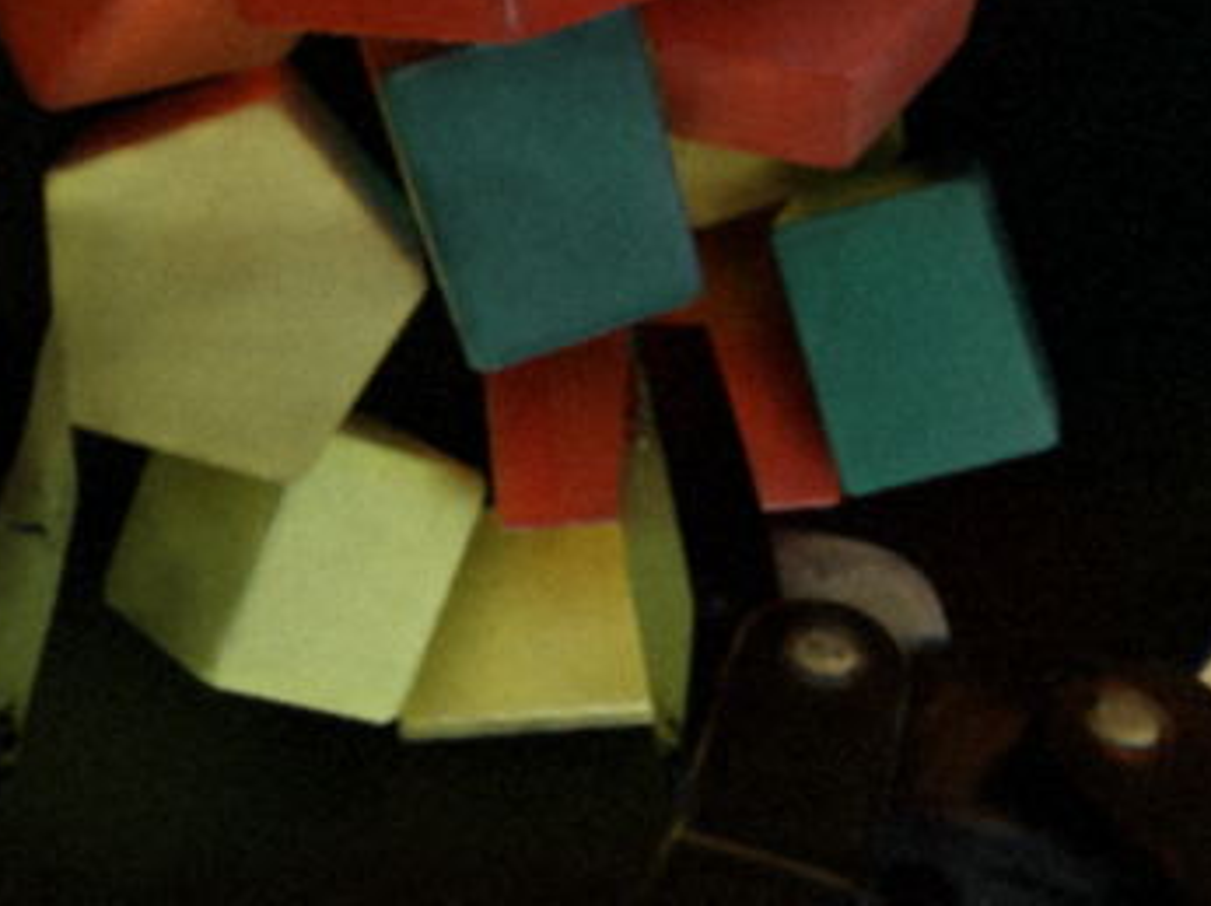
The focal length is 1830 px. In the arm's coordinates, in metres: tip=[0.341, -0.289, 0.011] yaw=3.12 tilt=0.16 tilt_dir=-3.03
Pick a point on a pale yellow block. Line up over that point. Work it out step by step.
Pale yellow block: pixel (355, 631)
Where the gripper would land: (321, 274)
Offset right in the picture ≈ 0.004 m
Offset up in the picture ≈ -0.057 m
Picture right, in the arm's axes = (cos(yaw), sin(yaw)) = (cos(3.12), sin(3.12)) = (-1.000, 0.022)
Picture up, in the arm's axes = (-sin(yaw), cos(yaw)) = (-0.022, -1.000)
Move = offset right * picture right + offset up * picture up = 0.004 * (-1.000, 0.022) + (-0.057) * (-0.022, -1.000) = (-0.003, 0.057) m
New position = tip + move = (0.341, -0.289) + (-0.003, 0.057) = (0.338, -0.232) m
Length of the move = sqrt((-0.003)^2 + 0.057^2) = 0.057 m
Already lined up (within 0.02 m)? 0.057 >= 0.02, so no
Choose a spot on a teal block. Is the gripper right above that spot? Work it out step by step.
Teal block: pixel (918, 334)
Where the gripper would land: (321, 274)
Offset right in the picture ≈ 0.067 m
Offset up in the picture ≈ -0.016 m
Picture right, in the arm's axes = (cos(yaw), sin(yaw)) = (cos(3.12), sin(3.12)) = (-1.000, 0.022)
Picture up, in the arm's axes = (-sin(yaw), cos(yaw)) = (-0.022, -1.000)
Move = offset right * picture right + offset up * picture up = 0.067 * (-1.000, 0.022) + (-0.016) * (-0.022, -1.000) = (-0.067, 0.017) m
New position = tip + move = (0.341, -0.289) + (-0.067, 0.017) = (0.274, -0.272) m
Length of the move = sqrt((-0.067)^2 + 0.017^2) = 0.069 m
Lined up (within 0.02 m)? 0.069 >= 0.02, so no
